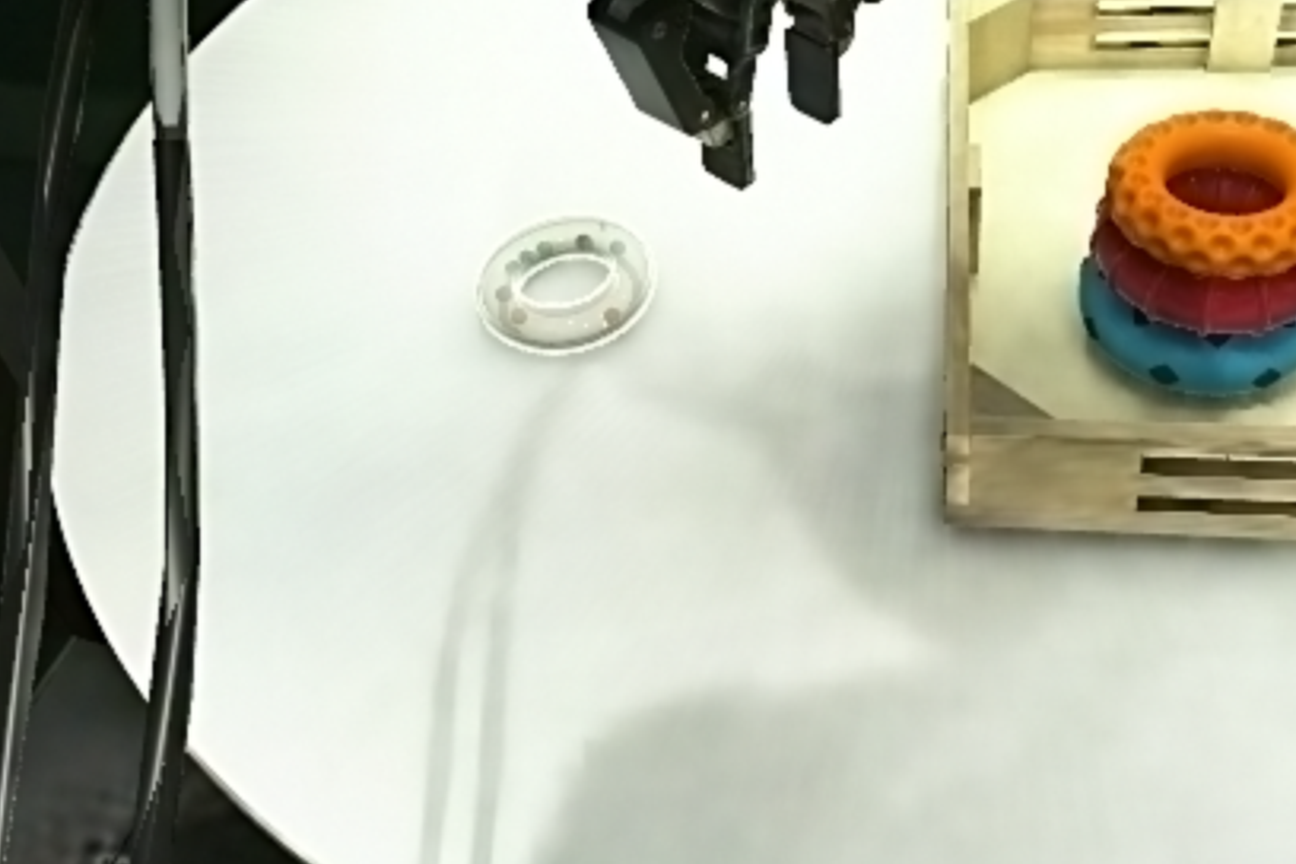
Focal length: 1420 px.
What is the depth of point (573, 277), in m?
0.670
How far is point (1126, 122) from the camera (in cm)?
69.9
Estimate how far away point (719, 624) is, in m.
0.518
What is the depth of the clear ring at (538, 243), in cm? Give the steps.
Physical size ≈ 8.1 cm
Edges: (477, 300), (653, 265)
Size in the image = √((653 − 477)² + (300 − 265)²) = 179 px
Distance from the camera = focal length × physical size ÷ size in the image = 1420 × 8.1 ÷ 179 = 64.3 cm
